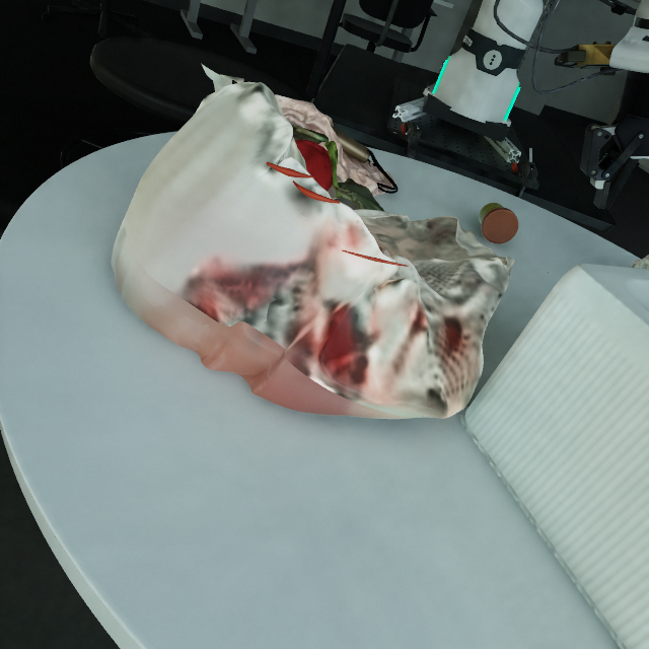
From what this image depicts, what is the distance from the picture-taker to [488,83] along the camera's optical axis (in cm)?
120.8

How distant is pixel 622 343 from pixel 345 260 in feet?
0.629

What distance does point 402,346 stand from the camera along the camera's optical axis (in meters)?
0.474

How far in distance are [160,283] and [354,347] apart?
154mm

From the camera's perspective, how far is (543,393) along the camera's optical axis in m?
0.457

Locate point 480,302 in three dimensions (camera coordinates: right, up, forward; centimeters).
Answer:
(13.0, 1.8, 53.4)

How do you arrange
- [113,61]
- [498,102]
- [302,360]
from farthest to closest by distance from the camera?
[113,61] > [498,102] > [302,360]

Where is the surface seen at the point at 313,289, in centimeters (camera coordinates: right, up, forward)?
(-0.8, 2.5, 46.3)

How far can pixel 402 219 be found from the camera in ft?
2.288

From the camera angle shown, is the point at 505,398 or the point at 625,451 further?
the point at 505,398

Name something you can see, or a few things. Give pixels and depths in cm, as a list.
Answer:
- white bag [302,284]: 47.1 cm

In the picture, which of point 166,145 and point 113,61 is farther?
point 113,61

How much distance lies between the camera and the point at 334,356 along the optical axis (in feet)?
1.460

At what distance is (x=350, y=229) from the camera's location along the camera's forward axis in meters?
0.470

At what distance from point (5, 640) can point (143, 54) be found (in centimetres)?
142.3

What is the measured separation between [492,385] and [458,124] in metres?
0.880

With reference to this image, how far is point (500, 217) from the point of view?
87.3cm

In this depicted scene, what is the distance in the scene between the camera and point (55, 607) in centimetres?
104.4
